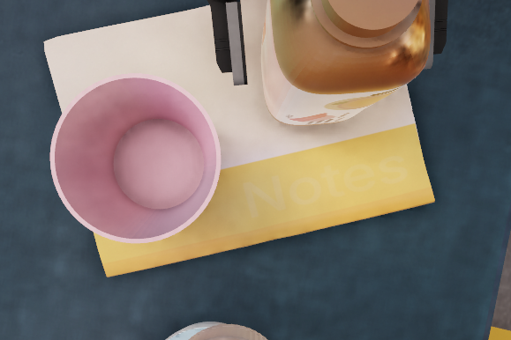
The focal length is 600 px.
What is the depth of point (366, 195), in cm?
36.9
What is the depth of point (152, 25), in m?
0.360
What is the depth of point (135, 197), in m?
0.357
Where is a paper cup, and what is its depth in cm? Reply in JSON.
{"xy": [143, 176], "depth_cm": 35.6}
